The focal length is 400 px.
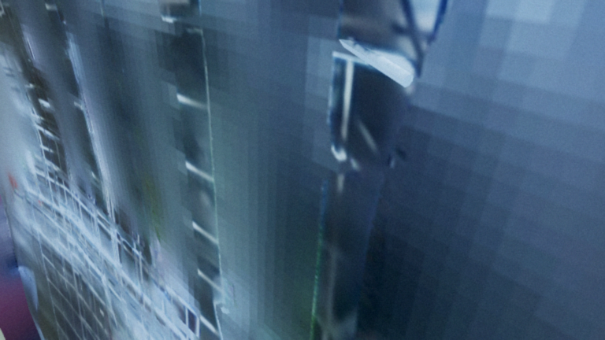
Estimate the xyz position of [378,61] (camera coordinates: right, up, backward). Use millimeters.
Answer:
(27, 39, -144)

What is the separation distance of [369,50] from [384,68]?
11mm

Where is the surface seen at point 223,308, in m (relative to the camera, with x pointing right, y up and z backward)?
(-0.061, -0.106, -0.309)

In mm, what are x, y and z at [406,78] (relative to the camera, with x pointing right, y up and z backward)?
(35, 31, -136)

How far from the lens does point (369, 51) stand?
148 mm

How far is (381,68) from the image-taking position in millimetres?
143

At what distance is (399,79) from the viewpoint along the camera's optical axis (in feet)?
0.450

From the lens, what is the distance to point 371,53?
0.481 feet

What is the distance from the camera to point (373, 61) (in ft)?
0.477

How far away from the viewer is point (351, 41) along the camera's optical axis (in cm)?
15.4

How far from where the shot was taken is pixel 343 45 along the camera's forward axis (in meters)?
0.157

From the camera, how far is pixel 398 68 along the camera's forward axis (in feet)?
0.454

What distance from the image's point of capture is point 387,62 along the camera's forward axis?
5.58 inches
